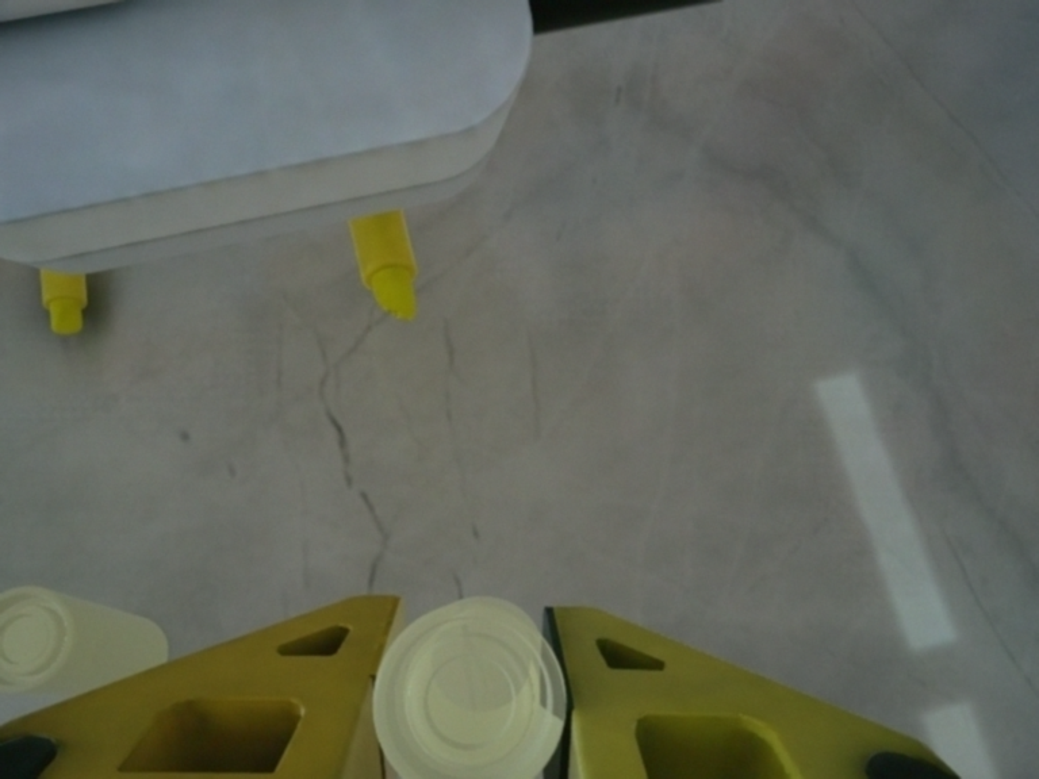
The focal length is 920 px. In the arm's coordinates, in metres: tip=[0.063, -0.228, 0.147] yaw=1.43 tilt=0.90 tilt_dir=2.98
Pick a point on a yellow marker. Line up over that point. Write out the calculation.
Yellow marker: at (68, 317)
Going straight down, the gripper lands at: (477, 672)
Gap right in the picture ≈ -0.082 m
Gap up in the picture ≈ 0.066 m
Picture right, in the arm's axes = (cos(yaw), sin(yaw)) = (cos(1.43), sin(1.43)) = (0.140, 0.990)
Picture up, in the arm's axes = (-sin(yaw), cos(yaw)) = (-0.990, 0.140)
Move = gap right × picture right + gap up × picture up = -0.082 × (0.140, 0.990) + 0.066 × (-0.990, 0.140) = (-0.077, -0.072) m
Target = tip + move = (0.063, -0.228) + (-0.077, -0.072) = (-0.014, -0.300) m
Length of the move = √((-0.077)² + (-0.072)²) = 0.105 m
Lined up before the move (within 0.02 m)? 0.105 ≥ 0.02, so no
